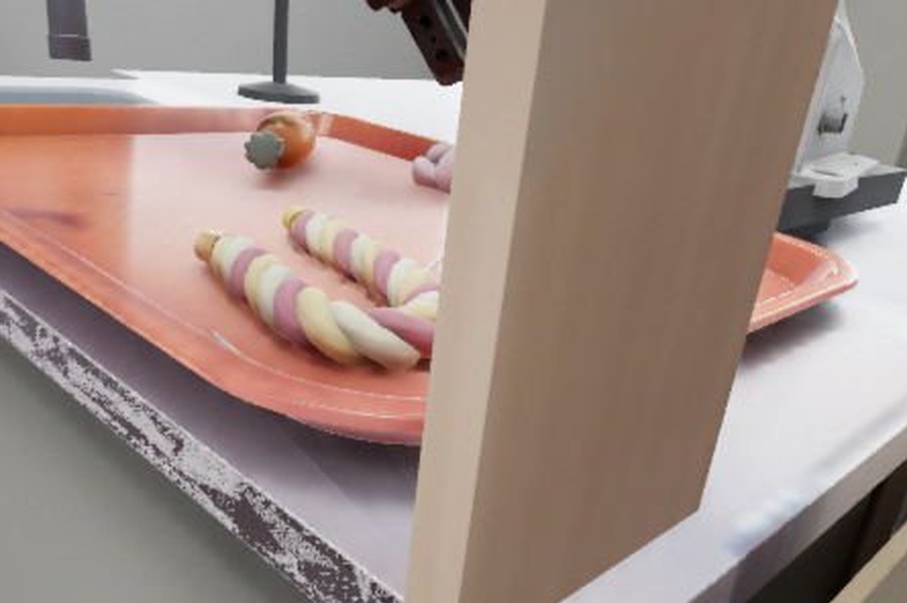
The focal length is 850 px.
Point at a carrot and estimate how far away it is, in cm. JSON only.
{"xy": [278, 131], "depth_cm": 44.1}
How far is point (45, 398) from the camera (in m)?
0.302
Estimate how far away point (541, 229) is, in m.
0.116
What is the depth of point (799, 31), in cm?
15.0
